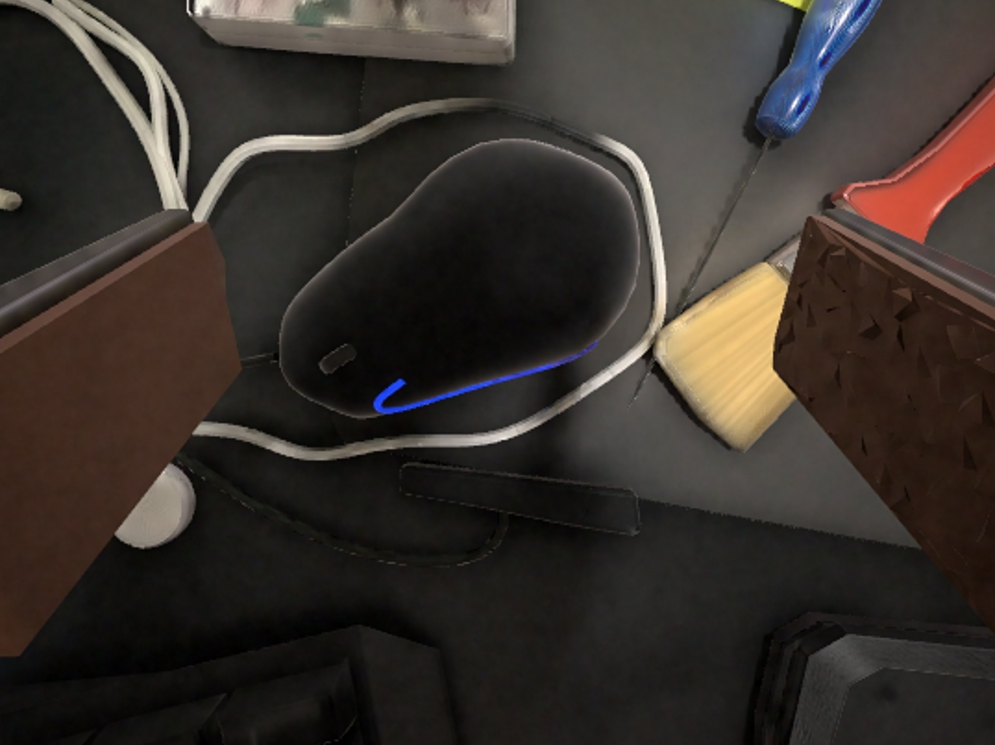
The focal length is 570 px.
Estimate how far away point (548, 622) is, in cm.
18.7
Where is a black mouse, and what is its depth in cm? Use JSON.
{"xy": [503, 304], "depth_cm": 14.6}
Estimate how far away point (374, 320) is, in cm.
15.2
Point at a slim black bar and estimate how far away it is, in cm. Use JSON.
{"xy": [600, 500], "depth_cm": 17.9}
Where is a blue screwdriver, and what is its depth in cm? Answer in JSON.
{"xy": [814, 58], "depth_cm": 17.4}
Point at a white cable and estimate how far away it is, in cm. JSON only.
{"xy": [213, 191], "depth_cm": 18.7}
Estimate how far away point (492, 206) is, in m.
0.14
